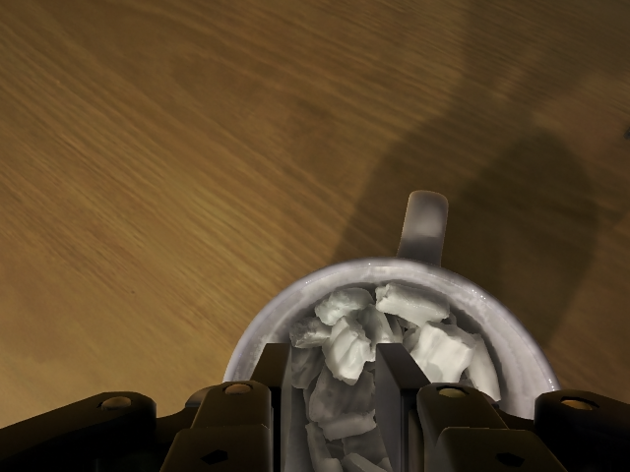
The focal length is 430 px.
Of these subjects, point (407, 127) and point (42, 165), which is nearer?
point (407, 127)

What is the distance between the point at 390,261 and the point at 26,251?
0.257 metres

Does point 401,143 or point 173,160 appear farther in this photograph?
point 173,160

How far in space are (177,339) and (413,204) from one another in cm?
16.6

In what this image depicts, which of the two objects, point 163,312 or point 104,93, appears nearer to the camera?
point 163,312

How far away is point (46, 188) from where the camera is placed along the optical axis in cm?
29.6

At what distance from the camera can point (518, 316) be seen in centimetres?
22.8

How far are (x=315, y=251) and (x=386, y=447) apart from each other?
0.158m

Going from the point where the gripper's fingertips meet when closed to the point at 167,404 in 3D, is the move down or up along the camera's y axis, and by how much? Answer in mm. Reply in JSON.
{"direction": "down", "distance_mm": 58}

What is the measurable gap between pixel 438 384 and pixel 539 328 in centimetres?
17.4

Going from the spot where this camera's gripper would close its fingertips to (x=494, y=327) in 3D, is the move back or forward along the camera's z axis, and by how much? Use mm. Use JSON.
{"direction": "forward", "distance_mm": 52}

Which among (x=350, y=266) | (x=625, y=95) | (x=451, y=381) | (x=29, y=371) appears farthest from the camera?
(x=29, y=371)

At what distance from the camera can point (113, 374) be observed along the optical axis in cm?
26.3

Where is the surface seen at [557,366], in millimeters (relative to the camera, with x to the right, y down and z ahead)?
(123, 66, 220)

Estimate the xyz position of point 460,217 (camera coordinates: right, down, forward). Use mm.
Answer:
(81, -10, 242)

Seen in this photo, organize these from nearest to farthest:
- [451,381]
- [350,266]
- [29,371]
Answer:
1. [350,266]
2. [451,381]
3. [29,371]

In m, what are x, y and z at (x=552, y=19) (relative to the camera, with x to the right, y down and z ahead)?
(0.138, -0.126, 0.253)

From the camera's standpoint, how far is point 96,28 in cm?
31.3

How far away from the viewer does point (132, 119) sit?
0.293m

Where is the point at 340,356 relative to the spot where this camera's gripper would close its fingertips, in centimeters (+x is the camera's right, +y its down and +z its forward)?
(0.6, 1.4, 7.6)

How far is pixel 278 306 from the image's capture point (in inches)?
6.36

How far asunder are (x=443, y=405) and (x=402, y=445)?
2.0 centimetres

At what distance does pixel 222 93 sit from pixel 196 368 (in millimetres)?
173

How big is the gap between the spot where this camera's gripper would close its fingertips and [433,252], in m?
0.068

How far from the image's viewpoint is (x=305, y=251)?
255 millimetres

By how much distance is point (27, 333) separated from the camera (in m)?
0.278

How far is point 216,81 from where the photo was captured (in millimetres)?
287
